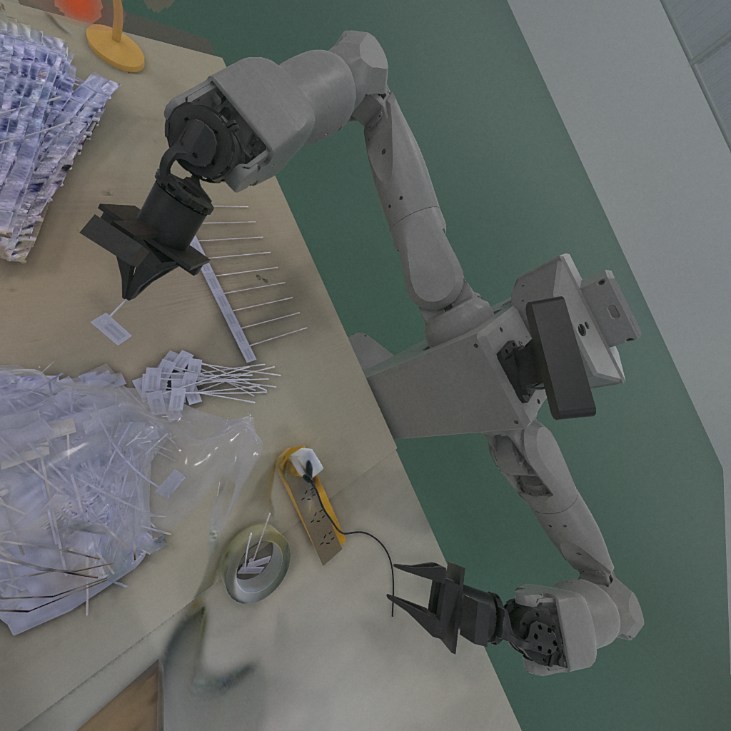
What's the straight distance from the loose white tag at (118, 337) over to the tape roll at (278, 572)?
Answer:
438 mm
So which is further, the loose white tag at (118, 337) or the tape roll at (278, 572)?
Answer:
The tape roll
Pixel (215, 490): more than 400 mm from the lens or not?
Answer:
Yes
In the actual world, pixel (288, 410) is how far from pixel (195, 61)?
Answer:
869 mm
